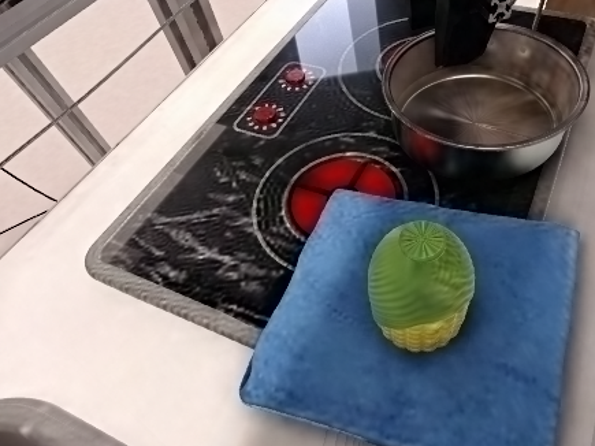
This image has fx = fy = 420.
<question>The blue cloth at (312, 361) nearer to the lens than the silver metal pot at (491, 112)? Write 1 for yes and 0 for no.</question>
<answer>1</answer>
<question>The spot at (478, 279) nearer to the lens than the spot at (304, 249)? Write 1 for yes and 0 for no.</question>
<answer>1</answer>
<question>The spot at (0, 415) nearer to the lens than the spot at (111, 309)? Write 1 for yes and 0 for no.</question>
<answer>1</answer>
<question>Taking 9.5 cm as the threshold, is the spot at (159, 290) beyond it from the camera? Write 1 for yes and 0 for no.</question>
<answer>1</answer>
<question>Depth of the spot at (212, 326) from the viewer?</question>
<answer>17.8 cm</answer>
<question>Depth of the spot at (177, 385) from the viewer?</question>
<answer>17.0 cm</answer>
